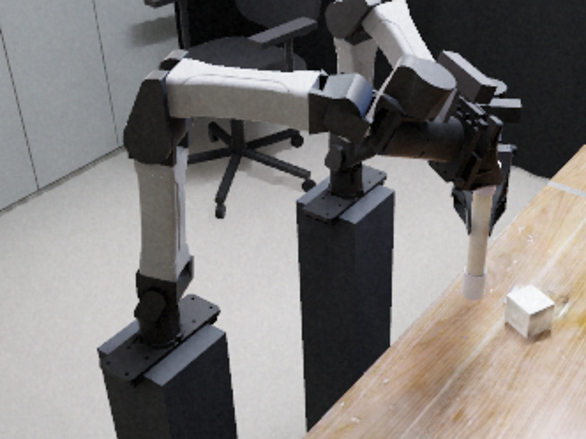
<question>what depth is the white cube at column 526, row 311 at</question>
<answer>approx. 4.1 ft</answer>
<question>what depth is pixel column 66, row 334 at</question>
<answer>approx. 8.7 ft</answer>
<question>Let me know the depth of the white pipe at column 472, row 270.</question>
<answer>approx. 3.9 ft</answer>
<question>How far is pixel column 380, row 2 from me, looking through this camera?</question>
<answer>approx. 4.3 ft</answer>
